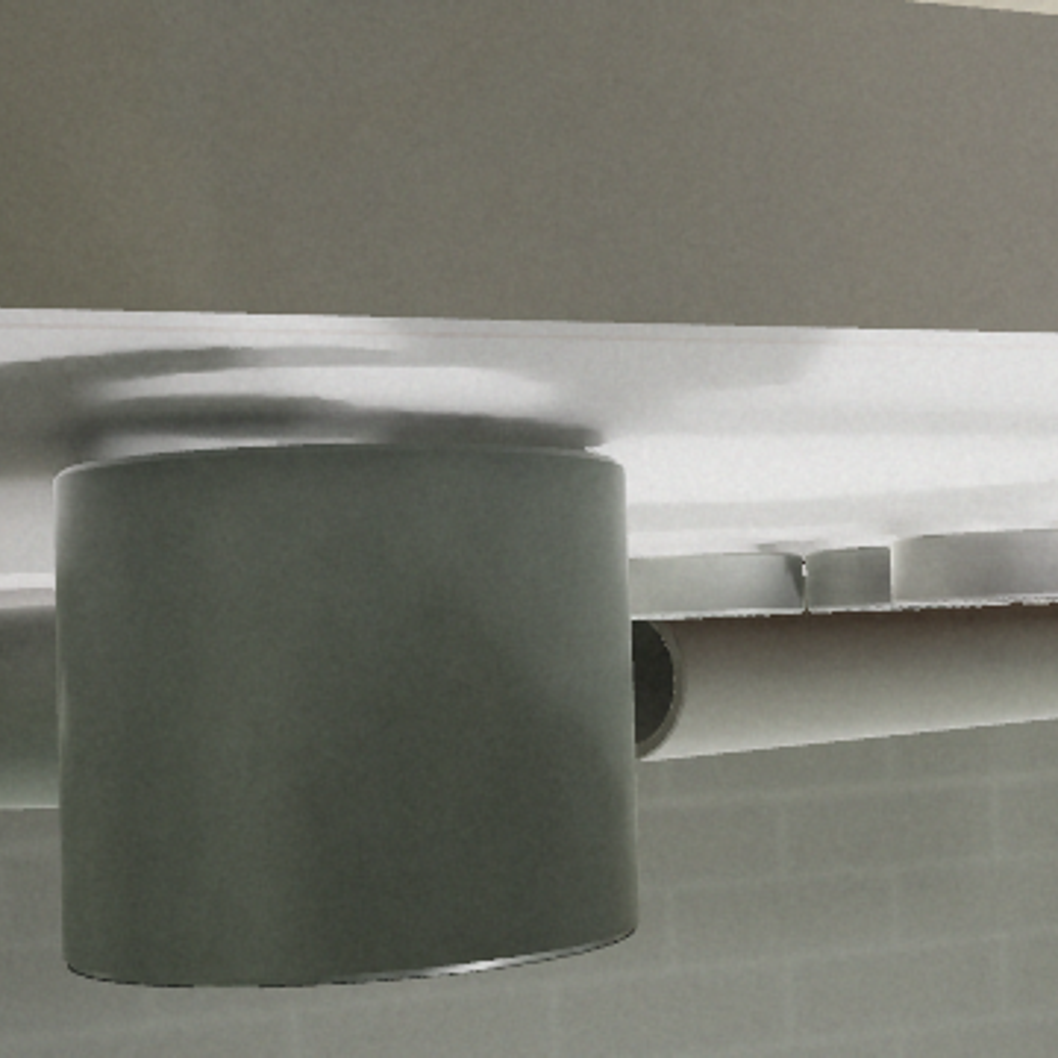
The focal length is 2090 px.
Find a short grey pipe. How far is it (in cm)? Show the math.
Location: (315, 753)
Edges: (58, 721), (634, 707)
Apparent size = sqrt((634 - 58)^2 + (721 - 707)^2) = 576 px
True size ≈ 2.5 cm
Depth = focal length * true size / apparent size = 2090 * 2.5 / 576 = 9.1 cm
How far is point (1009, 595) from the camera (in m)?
0.18
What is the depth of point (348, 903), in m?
0.08
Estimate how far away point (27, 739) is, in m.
0.25
